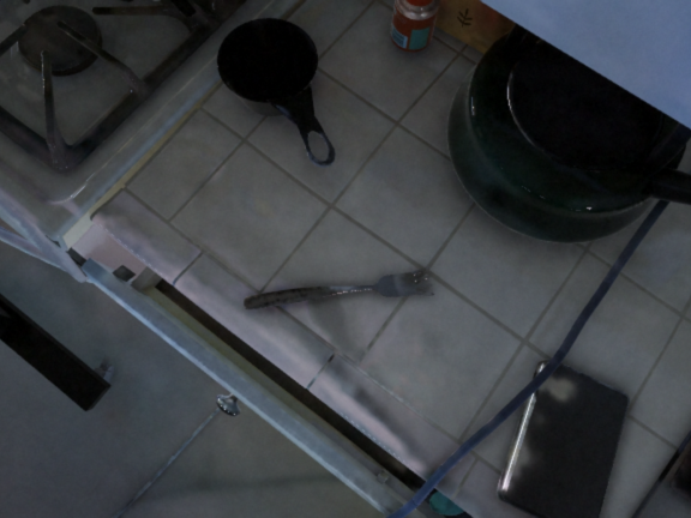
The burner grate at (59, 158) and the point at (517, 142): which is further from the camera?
burner grate at (59, 158)

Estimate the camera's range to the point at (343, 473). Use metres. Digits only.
0.507

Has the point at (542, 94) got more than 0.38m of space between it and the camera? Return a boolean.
True

